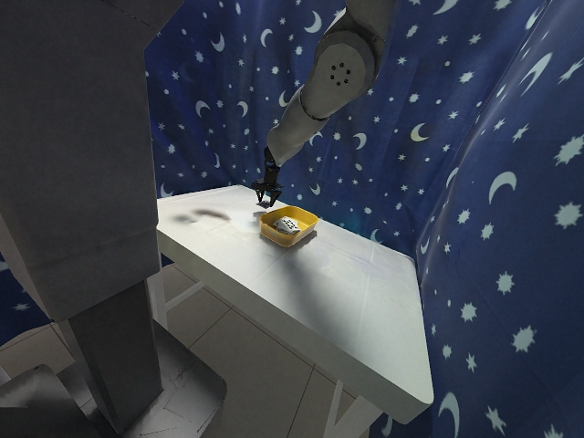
the yellow plastic tray at (292, 212) depth beyond pixel (134, 377): 38 centimetres
distance from camera to pixel (113, 334): 39 centimetres
depth diff pixel (68, 386) - pixel (100, 320): 23 centimetres
distance from camera to pixel (151, 160): 30 centimetres
pixel (352, 54) distance from viewpoint: 29 centimetres
